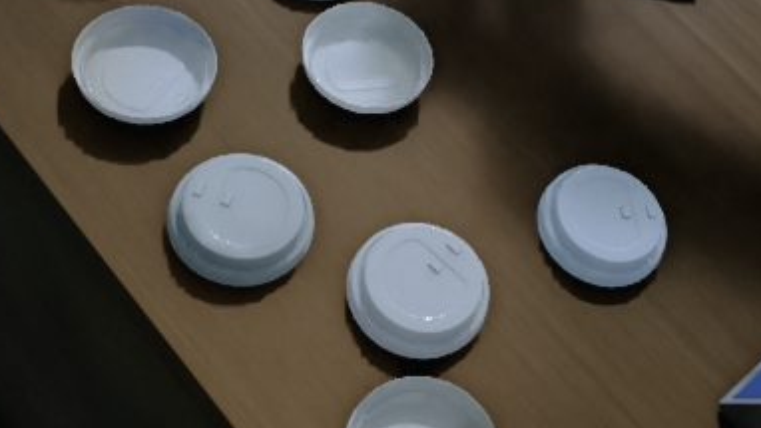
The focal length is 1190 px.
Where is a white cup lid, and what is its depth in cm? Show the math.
Position in the image: (429, 267)
Edges: (347, 290), (487, 290)
Size in pixels = 487 − 347 = 140 px
True size ≈ 8.0 cm
Distance from the camera = focal length × true size ÷ size in pixels = 1190 × 8.0 ÷ 140 = 68.0 cm
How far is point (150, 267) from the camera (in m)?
0.645
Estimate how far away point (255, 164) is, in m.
0.676
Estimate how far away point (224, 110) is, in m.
0.712
